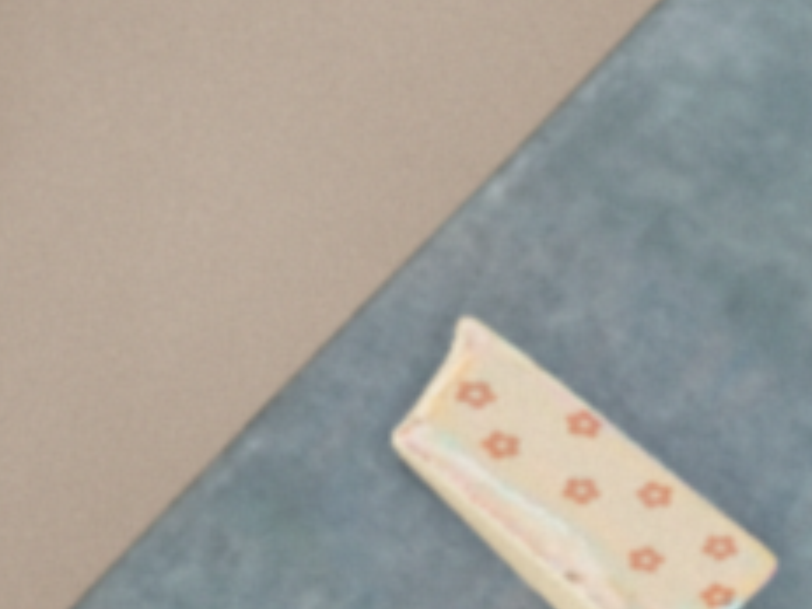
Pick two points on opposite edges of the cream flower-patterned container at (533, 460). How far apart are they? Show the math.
True size ≈ 7.1 cm
Opposite edges: (518, 569), (626, 435)
Size in pixels = √((626 − 518)² + (569 − 435)²) = 172 px
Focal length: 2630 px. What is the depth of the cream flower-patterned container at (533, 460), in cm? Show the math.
Depth = focal length × true size ÷ size in pixels = 2630 × 7.1 ÷ 172 = 108.6 cm
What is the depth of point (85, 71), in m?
1.852
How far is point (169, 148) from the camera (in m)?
1.851
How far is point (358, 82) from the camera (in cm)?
187.2
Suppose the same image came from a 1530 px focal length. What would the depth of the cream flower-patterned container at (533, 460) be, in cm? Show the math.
Depth = focal length × true size ÷ size in pixels = 1530 × 7.1 ÷ 172 = 63.2 cm
